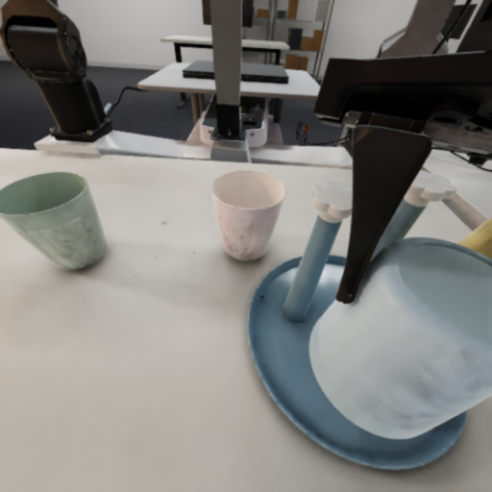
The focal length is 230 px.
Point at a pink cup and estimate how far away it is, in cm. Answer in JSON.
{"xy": [238, 216], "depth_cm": 21.8}
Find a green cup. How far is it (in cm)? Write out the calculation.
Location: (65, 199)
Edge pixels: (35, 175), (66, 268)
Apparent span = √((66 − 35)² + (268 − 175)²) = 98 px
Physical span ≈ 10.0 cm
Depth = focal length × physical span ÷ apparent span = 230 × 10.0 ÷ 98 = 23.5 cm
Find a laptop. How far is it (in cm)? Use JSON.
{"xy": [264, 75], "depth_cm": 69.0}
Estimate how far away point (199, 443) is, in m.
0.158
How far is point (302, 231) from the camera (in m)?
0.321
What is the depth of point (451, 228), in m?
0.341
